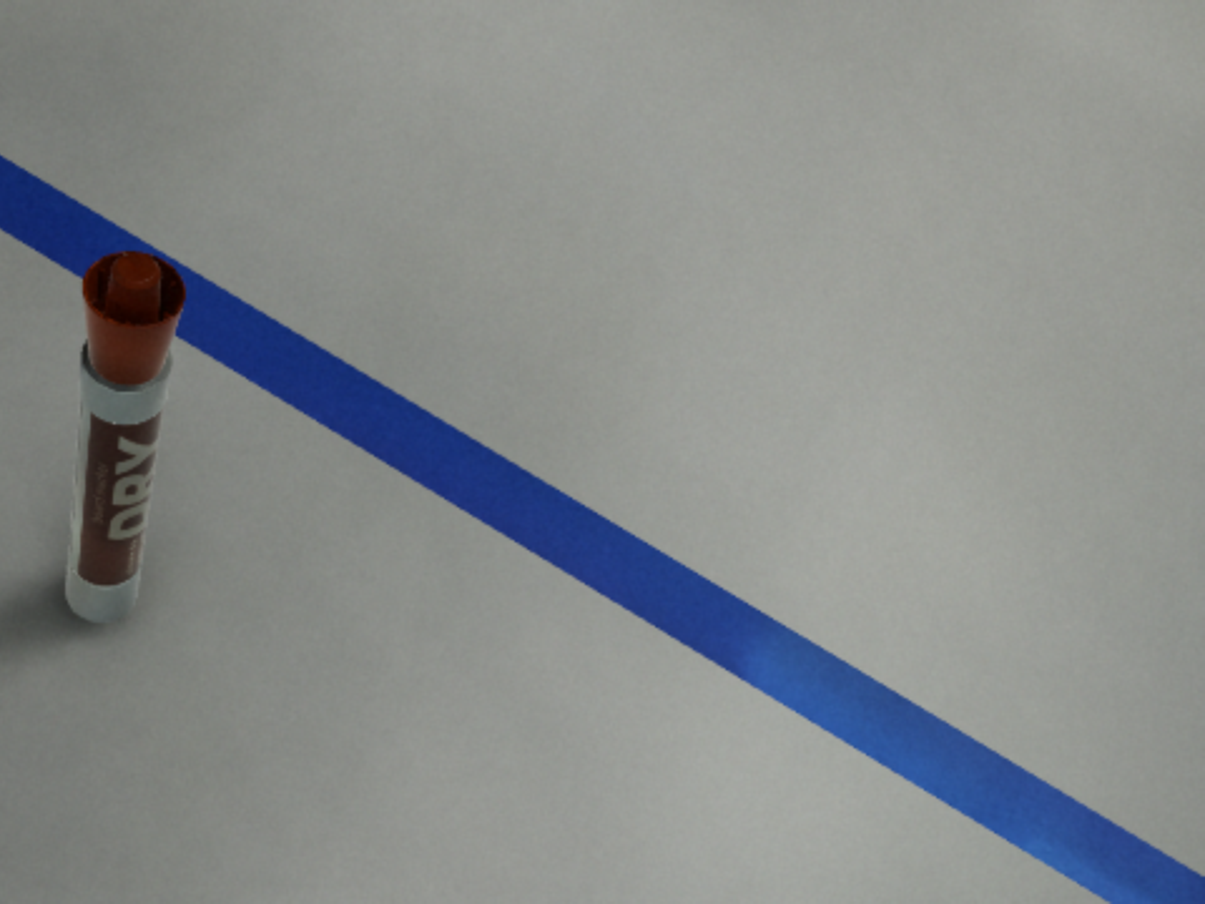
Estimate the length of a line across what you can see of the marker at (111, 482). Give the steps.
Actual size ≈ 1.7 cm
Edge pixels: (73, 478), (153, 488)
Size in pixels = sqrt((153 - 73)^2 + (488 - 478)^2) = 81 px
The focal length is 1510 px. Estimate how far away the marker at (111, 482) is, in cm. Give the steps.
Distance from the camera = focal length * actual size / size in pixels = 1510 * 1.7 / 81 = 31.7 cm
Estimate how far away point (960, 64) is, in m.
0.59
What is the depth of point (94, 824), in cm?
34.2
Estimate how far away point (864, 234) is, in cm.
52.1
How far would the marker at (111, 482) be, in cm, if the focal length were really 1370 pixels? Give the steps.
Distance from the camera = focal length * actual size / size in pixels = 1370 * 1.7 / 81 = 28.8 cm
